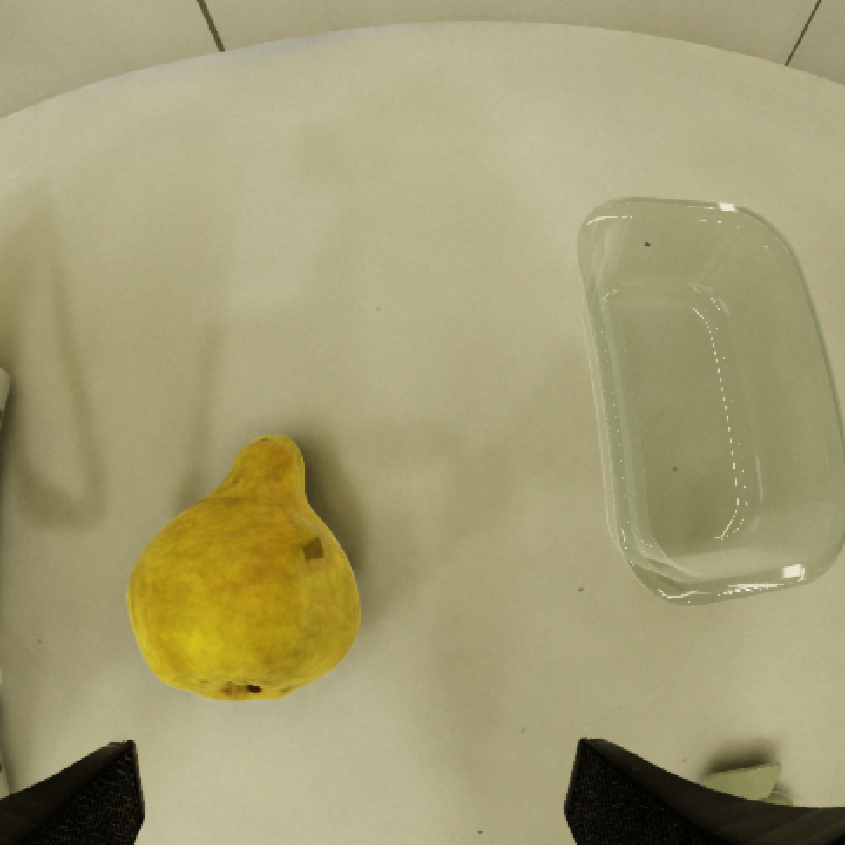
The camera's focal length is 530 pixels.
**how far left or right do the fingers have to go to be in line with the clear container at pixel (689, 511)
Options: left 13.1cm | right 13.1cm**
right 13.1cm

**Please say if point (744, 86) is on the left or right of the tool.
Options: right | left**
right

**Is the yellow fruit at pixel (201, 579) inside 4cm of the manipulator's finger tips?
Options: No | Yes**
No

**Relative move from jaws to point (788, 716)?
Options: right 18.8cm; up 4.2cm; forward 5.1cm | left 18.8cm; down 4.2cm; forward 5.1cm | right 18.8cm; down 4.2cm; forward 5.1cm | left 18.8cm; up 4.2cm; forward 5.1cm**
right 18.8cm; down 4.2cm; forward 5.1cm

